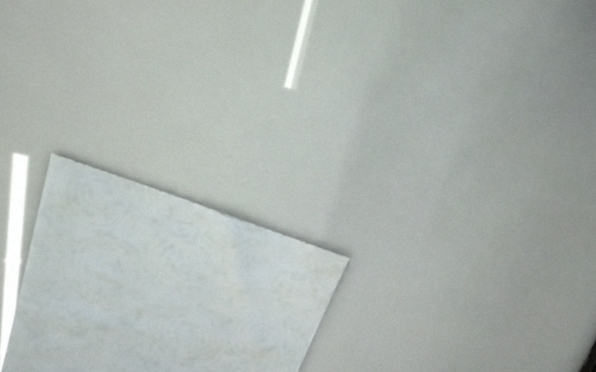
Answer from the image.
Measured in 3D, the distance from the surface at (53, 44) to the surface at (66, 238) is 4.2 inches.
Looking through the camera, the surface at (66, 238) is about 7.8 inches away.
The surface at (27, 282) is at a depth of 7.8 inches.
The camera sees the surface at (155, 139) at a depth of 7.7 inches.
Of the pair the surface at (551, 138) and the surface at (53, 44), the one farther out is the surface at (551, 138).
